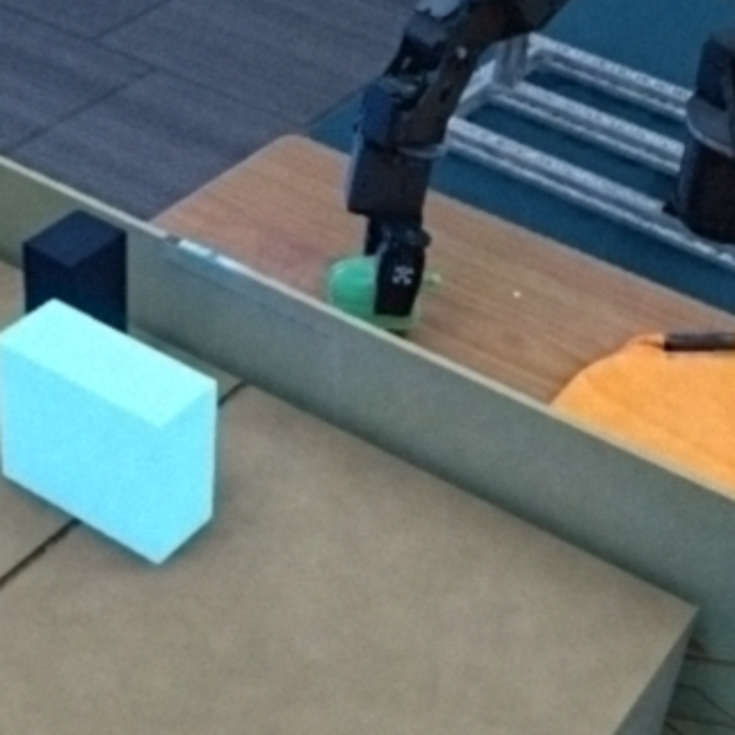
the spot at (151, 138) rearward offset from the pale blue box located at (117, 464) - 197.6 cm
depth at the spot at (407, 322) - 97.7 cm
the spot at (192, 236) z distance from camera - 106.6 cm
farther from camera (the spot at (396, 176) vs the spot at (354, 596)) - the spot at (396, 176)
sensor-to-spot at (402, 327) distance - 98.1 cm
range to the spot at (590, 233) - 118.3 cm
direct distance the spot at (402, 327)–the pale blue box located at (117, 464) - 34.5 cm
